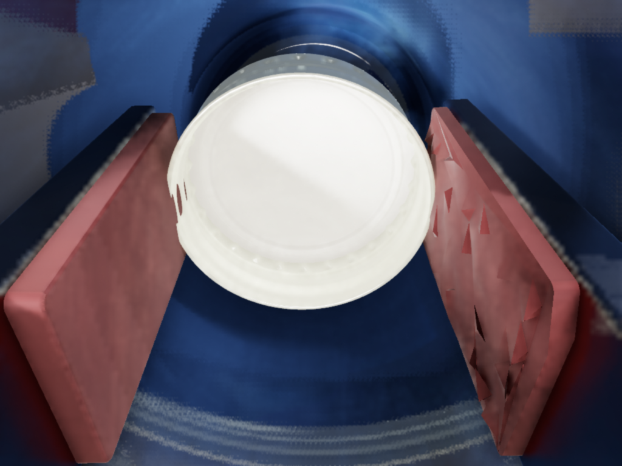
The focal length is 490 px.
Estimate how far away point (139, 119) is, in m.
0.067
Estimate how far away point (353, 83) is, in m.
0.061
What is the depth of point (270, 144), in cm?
7.9
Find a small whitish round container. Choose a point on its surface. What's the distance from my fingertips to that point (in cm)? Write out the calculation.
Where the fingertips would meet: pixel (301, 173), depth ≈ 7.8 cm
Small whitish round container: pixel (287, 224), depth ≈ 8.7 cm
Ahead = object depth - fingertip depth = 8.7 - 7.8 = 0.9 cm
Right of the fingertips ≈ -0.3 cm
Down from the fingertips ≈ 0.8 cm
Distance = √(ahead² + right² + down²) = √(0.9² + (-0.3)² + 0.8²) = 1.2 cm
